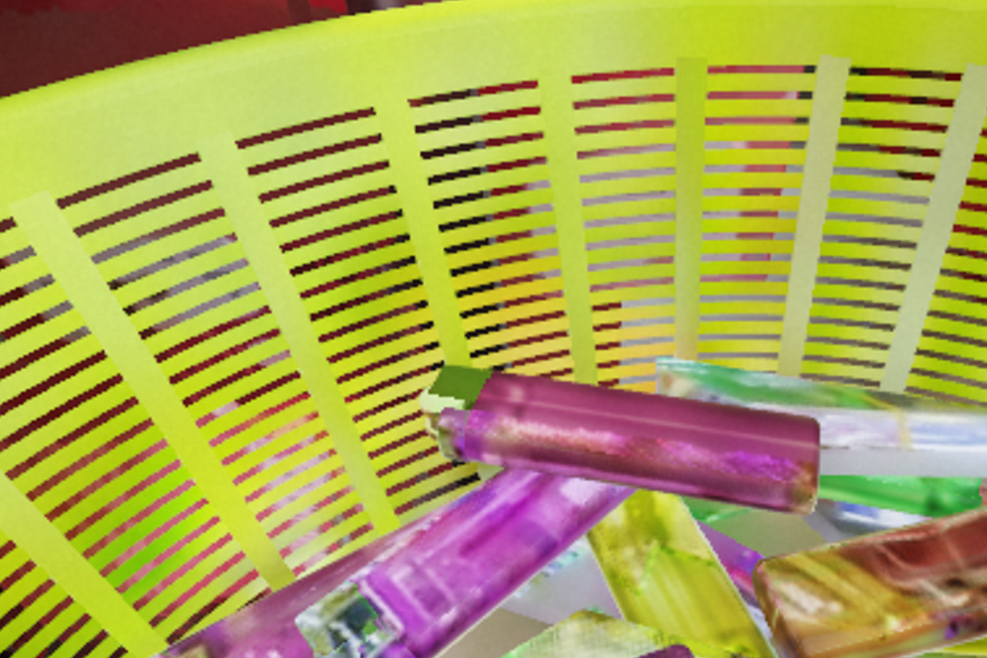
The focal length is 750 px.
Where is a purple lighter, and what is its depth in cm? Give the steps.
Pixel: (484, 567)
Edge pixels: (430, 517), (498, 607)
Apparent size = √((498 − 430)² + (607 − 517)²) = 113 px
Physical size ≈ 2.1 cm
Distance from the camera = focal length × physical size ÷ apparent size = 750 × 2.1 ÷ 113 = 13.9 cm
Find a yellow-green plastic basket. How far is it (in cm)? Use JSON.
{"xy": [852, 22], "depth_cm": 14.6}
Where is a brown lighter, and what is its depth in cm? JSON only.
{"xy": [834, 622], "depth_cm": 12.0}
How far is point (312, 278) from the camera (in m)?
0.15
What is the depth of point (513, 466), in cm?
14.2
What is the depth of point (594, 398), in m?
0.14
